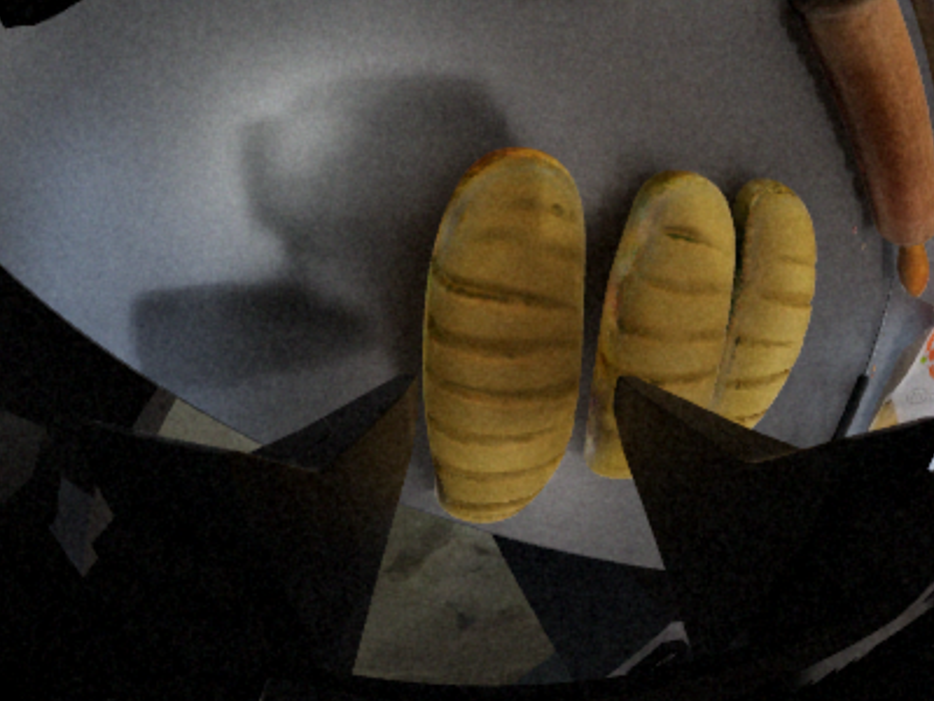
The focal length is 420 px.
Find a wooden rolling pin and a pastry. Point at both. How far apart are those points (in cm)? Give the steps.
Wooden rolling pin: at (904, 204), depth ≈ 17.1 cm
Pastry: at (486, 288), depth ≈ 9.8 cm
Gap in the image plane ≈ 27.1 cm
Depth gap = 17.1 − 9.8 = 7.3 cm
Distance = √(gap in the image plane² + depth gap²) = √(27.1² + 7.3²) = 28.1 cm
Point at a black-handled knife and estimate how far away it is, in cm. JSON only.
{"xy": [855, 396], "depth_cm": 30.1}
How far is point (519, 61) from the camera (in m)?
0.113
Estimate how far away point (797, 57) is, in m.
0.154
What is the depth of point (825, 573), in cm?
3.7
